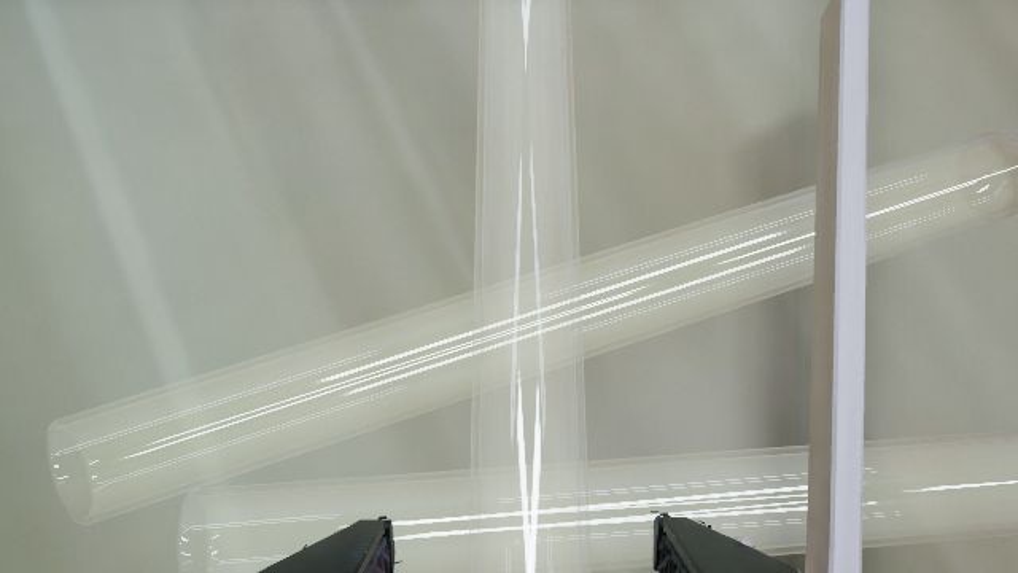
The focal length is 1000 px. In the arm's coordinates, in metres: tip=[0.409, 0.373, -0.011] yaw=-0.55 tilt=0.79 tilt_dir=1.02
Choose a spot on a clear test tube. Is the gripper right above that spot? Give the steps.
Clear test tube: at (532, 452)
Where the gripper would land: (507, 563)
Gap right in the picture ≈ 0.003 m
Gap up in the picture ≈ 0.012 m
Picture right, in the arm's axes = (cos(yaw), sin(yaw)) = (cos(-0.55), sin(-0.55)) = (0.853, -0.523)
Picture up, in the arm's axes = (-sin(yaw), cos(yaw)) = (0.523, 0.853)
Move = gap right × picture right + gap up × picture up = 0.003 × (0.853, -0.523) + 0.012 × (0.523, 0.853) = (0.009, 0.009) m
Target = tip + move = (0.409, 0.373) + (0.009, 0.009) = (0.418, 0.382) m
Length of the move = √(0.009² + 0.009²) = 0.013 m
Lined up (within 0.02 m)? 0.013 < 0.02, so yes
